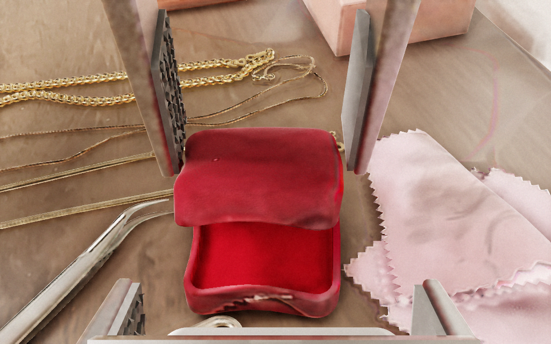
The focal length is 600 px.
**Please tell me the depth of the curved silver tweezers as seen from the camera.
A. 11.0 cm
B. 20.5 cm**
B. 20.5 cm

**Planning a pinch grasp on the red velvet box seen at (274, 251): how wide is it?
A. 1.5 cm
B. 4.9 cm
C. 8.6 cm
D. 2.7 cm**
B. 4.9 cm

**which is nearer, the gold curb necklace seen at (2, 87) or the flat gold snake necklace seen at (148, 197)
A. the flat gold snake necklace
B. the gold curb necklace**
A. the flat gold snake necklace

**What's the z-distance of the thin gold necklace seen at (305, 72) from the camera?
A. 56.1 cm
B. 28.6 cm**
B. 28.6 cm

**Measure the folded pink cloth seen at (460, 231) to the thin gold necklace seen at (305, 72), straight line.
A. 16.3 cm
B. 11.0 cm**
B. 11.0 cm

